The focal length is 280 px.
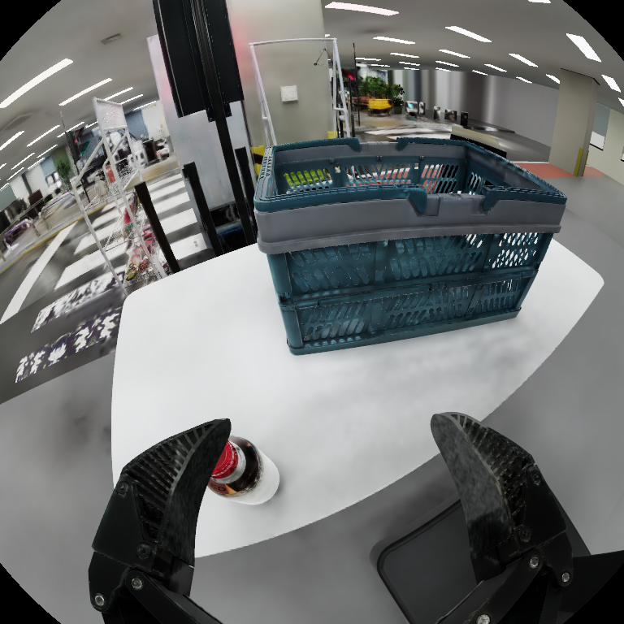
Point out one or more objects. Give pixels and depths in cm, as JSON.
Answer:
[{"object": "dark teal crate", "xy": [425, 270], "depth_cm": 53.2}, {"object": "black post", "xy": [202, 204], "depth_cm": 144.1}, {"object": "red capped bottle", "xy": [262, 479], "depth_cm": 22.9}]

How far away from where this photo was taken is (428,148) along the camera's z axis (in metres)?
0.46

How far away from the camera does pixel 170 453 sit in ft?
0.28

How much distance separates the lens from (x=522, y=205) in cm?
25.8

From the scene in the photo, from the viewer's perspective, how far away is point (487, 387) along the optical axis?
13.56 inches

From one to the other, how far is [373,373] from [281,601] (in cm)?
98.0

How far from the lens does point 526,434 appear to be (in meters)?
0.90

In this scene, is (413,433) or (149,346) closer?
(413,433)

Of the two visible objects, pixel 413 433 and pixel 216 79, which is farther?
pixel 216 79

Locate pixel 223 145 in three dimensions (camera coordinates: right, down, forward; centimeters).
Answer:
(-41.0, -76.5, 106.7)

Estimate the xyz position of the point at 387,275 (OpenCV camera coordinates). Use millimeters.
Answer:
(95, -46, 337)

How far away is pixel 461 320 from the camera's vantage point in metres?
0.41

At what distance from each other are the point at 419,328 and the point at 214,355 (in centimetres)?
33.6

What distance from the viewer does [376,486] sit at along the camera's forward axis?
0.910ft

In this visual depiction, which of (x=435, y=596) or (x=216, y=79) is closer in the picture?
(x=435, y=596)

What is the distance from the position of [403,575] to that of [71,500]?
1.55 meters

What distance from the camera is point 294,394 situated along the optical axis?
378 millimetres

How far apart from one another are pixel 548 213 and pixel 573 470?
1.30 meters
